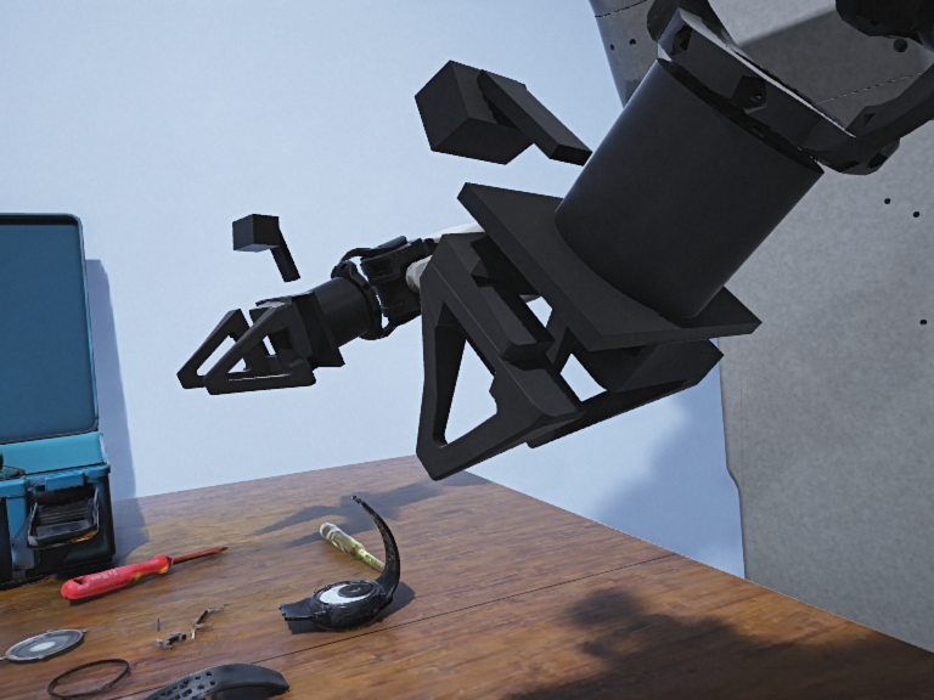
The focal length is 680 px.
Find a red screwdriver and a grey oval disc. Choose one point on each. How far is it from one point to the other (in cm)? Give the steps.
Red screwdriver: pixel (136, 570), depth ≈ 54.4 cm
Grey oval disc: pixel (45, 648), depth ≈ 43.2 cm
Offset in the image plane ≈ 1.4 cm
Depth offset = 54.4 - 43.2 = 11.2 cm
Distance = sqrt(offset in the image plane^2 + depth offset^2) = sqrt(1.4^2 + 11.2^2) = 11.3 cm
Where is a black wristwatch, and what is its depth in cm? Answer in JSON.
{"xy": [330, 613], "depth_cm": 42.2}
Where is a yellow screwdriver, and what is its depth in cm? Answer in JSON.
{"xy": [355, 551], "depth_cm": 56.0}
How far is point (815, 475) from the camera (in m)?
0.543
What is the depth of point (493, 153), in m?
0.272
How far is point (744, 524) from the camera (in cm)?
59.1
